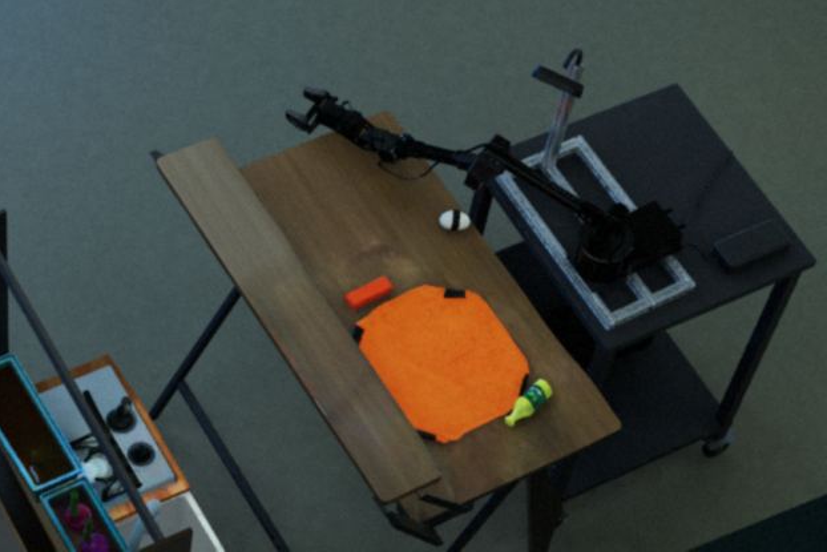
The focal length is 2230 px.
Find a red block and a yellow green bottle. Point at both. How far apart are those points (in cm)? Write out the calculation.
Red block: pixel (370, 290), depth ≈ 399.3 cm
Yellow green bottle: pixel (531, 397), depth ≈ 386.6 cm
Gap in the image plane ≈ 32.8 cm
Depth gap = 399.3 − 386.6 = 12.7 cm
Straight-line distance = √(gap in the image plane² + depth gap²) = √(32.8² + 12.7²) = 35.2 cm
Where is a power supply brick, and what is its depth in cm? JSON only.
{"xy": [775, 244], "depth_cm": 410.3}
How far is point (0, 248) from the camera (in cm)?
361.4
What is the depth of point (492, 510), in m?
3.940
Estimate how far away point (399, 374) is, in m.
3.906
